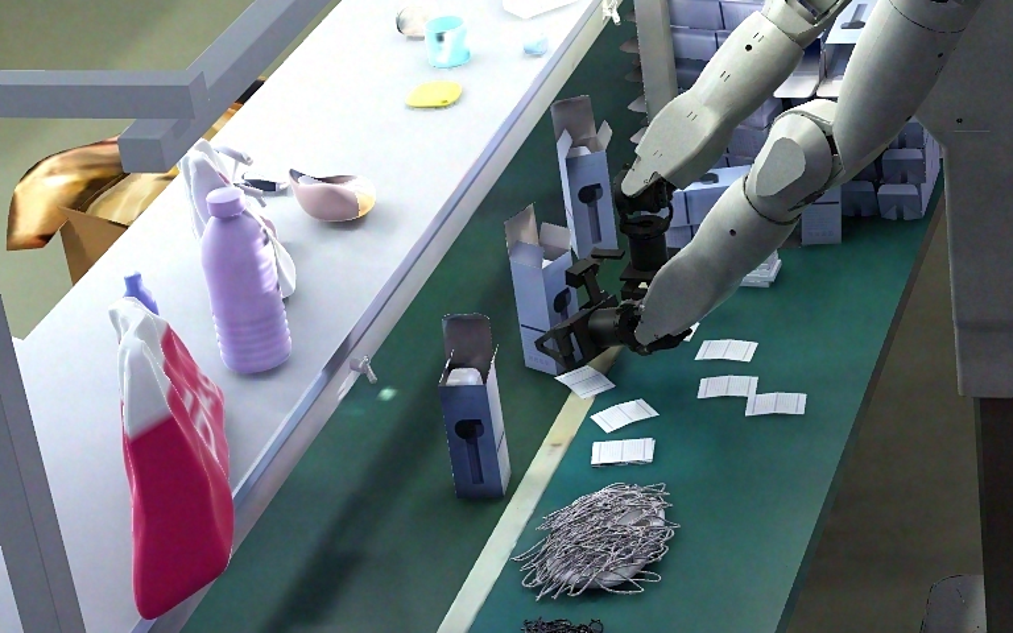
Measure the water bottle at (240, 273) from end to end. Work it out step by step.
True size ~ 22.0 cm
Edges: (222, 187), (261, 371)
Size in pixels = sqrt((261 - 222)**2 + (371 - 187)**2) = 188 px
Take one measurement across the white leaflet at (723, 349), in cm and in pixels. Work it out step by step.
True size ~ 8.4 cm
Edges: (699, 349), (754, 351)
Size in pixels = sqrt((754 - 699)**2 + (351 - 349)**2) = 55 px
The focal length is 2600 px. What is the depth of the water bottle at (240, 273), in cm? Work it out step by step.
Distance = focal length * true size / size in pixels = 2600 * 22.0 / 188 = 304.3 cm
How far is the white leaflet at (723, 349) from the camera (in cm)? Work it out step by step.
Distance = focal length * true size / size in pixels = 2600 * 8.4 / 55 = 397.1 cm
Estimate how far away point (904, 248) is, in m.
4.127
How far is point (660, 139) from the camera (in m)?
3.843
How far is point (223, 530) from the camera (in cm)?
264.1
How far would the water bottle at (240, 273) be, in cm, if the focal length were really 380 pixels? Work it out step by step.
Distance = focal length * true size / size in pixels = 380 * 22.0 / 188 = 44.5 cm
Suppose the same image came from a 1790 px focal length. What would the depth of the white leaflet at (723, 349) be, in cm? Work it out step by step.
Distance = focal length * true size / size in pixels = 1790 * 8.4 / 55 = 273.4 cm
